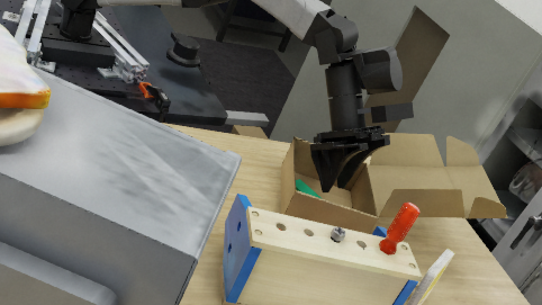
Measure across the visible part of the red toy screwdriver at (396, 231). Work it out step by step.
Physical span ≈ 8.2 cm
Edge pixels: (384, 253), (413, 204)
Apparent span = sqrt((413 - 384)^2 + (253 - 204)^2) = 57 px
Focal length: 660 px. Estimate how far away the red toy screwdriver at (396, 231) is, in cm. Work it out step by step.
Distance = focal length * physical span / apparent span = 660 * 8.2 / 57 = 94.9 cm
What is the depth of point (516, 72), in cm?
175.7
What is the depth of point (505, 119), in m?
1.823
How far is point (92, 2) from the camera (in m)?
1.239
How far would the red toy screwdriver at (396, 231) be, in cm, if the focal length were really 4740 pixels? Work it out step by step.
Distance = focal length * physical span / apparent span = 4740 * 8.2 / 57 = 681.9 cm
